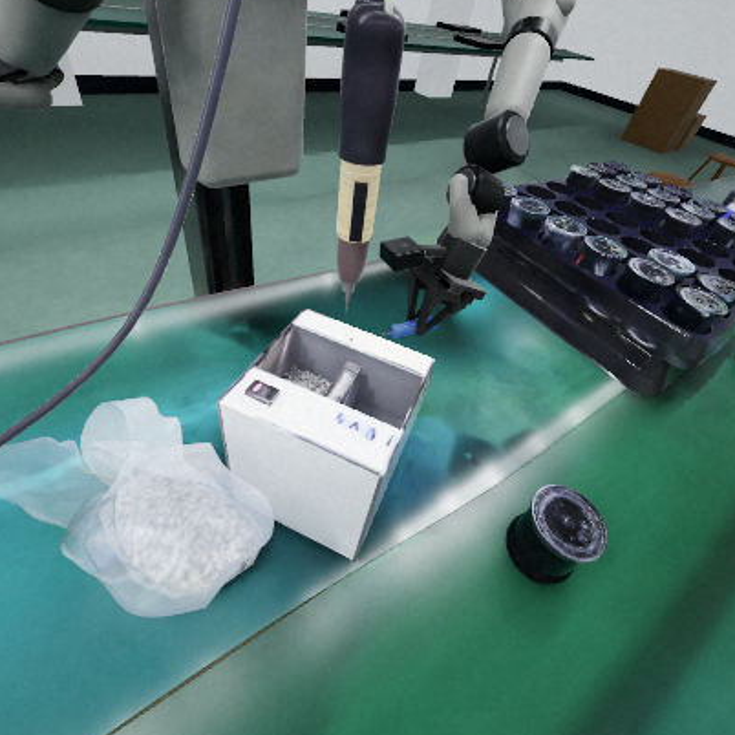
### Estimate the real-world distance between the black tray @ (x=606, y=342) and the point at (x=710, y=209).
a. 92.8 cm
b. 159.7 cm
c. 274.9 cm
d. 53.9 cm
d.

### Estimate the real-world distance between the white box @ (x=328, y=479) and the black motor housing @ (x=547, y=525).
a. 45.8 cm
b. 21.7 cm
c. 10.3 cm
d. 4.9 cm
b.

### Estimate the real-world distance between the point at (x=185, y=326) and the point at (x=644, y=176).
a. 112.7 cm
b. 177.2 cm
a.

### Estimate the real-world distance between the point at (x=106, y=617) and the point at (x=505, y=576).
a. 97.4 cm
b. 59.1 cm
c. 160.5 cm
d. 35.8 cm
d.

### Estimate the real-world distance between the point at (x=607, y=320) and the point at (x=331, y=512).
a. 54.2 cm
b. 101.3 cm
a.

### Distance from camera to the black tray @ (x=606, y=342): does it exceed 30 cm?
a. No
b. Yes
b.

